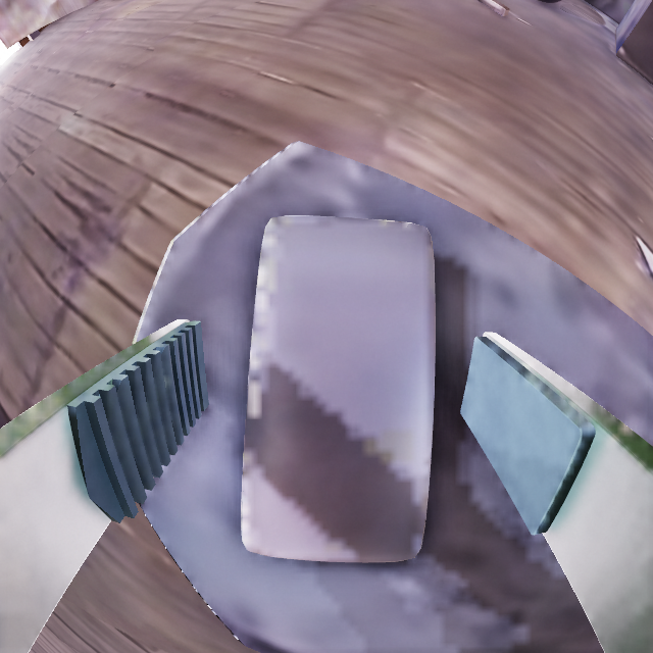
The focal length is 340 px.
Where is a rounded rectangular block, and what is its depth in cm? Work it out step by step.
Location: (367, 345)
Opposite edges: (248, 383), (434, 395)
Apparent span = √((434 - 248)² + (395 - 383)²) = 186 px
Actual span ≈ 5.1 cm
Depth = focal length × actual span / apparent span = 340 × 5.1 / 186 = 9.3 cm
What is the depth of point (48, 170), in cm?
24.5
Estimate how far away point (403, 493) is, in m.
0.081
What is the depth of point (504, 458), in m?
0.058
